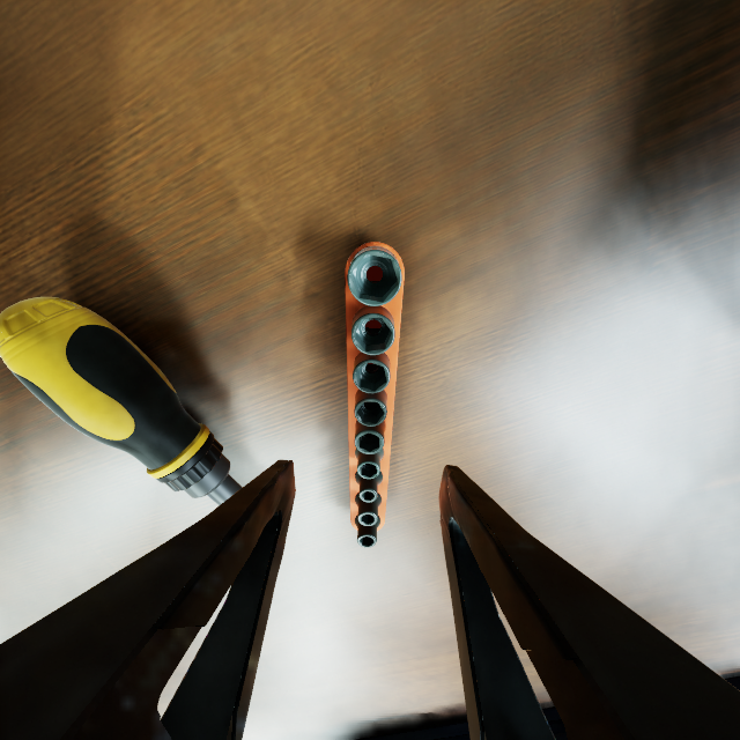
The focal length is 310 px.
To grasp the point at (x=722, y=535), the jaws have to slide right.
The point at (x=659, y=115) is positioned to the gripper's right.
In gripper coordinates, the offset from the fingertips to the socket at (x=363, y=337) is 0.1 inches left, 1.6 inches up and 0.9 inches forward.
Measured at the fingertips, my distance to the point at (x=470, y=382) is 2.2 inches.
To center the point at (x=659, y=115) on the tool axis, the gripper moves 3.3 inches right and 4.0 inches up.
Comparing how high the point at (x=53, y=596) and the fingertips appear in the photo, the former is lower.
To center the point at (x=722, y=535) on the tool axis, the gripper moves 7.0 inches right and 2.7 inches down.
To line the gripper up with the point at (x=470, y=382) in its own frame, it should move 1.6 inches right and 0.7 inches up.
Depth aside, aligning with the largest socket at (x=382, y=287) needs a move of 0.2 inches right and 2.2 inches up.
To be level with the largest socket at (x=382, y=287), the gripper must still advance 1.0 inches.
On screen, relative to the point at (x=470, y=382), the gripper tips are lower.
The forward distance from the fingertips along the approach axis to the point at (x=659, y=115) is 1.5 inches.
